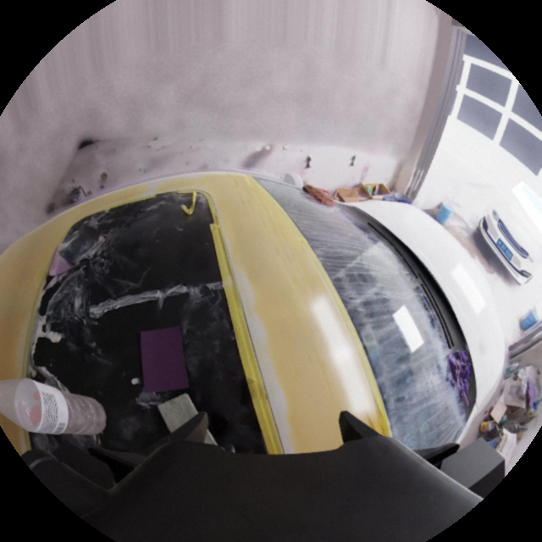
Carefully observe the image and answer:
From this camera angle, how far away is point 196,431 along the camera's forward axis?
0.306 feet

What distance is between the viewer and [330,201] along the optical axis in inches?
39.90

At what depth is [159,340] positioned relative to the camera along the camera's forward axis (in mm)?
317

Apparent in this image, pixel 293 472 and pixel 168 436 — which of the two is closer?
pixel 293 472

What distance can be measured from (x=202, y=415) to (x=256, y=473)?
117 millimetres

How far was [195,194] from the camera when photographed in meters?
0.617

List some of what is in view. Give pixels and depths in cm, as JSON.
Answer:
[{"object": "purple cloth", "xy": [461, 362], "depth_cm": 65.0}, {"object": "purple sandpaper scrap", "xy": [57, 269], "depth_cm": 36.8}, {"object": "clear plastic bottle", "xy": [91, 420], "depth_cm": 17.2}, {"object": "purple sandpaper sheet", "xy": [166, 376], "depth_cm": 28.2}]

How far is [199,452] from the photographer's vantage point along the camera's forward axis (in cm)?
2.2

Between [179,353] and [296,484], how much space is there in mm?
346

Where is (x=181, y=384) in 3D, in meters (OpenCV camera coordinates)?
(-0.137, 0.174, 0.278)

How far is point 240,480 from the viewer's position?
17 mm

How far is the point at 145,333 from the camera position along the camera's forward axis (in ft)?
1.040

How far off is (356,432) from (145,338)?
0.345 meters

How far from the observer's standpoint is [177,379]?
0.282m

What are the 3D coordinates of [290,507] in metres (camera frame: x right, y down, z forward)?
(0.002, 0.024, 0.012)

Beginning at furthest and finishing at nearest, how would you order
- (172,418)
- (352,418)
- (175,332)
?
(175,332) → (172,418) → (352,418)

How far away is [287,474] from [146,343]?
371mm

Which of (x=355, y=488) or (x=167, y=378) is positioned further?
(x=167, y=378)
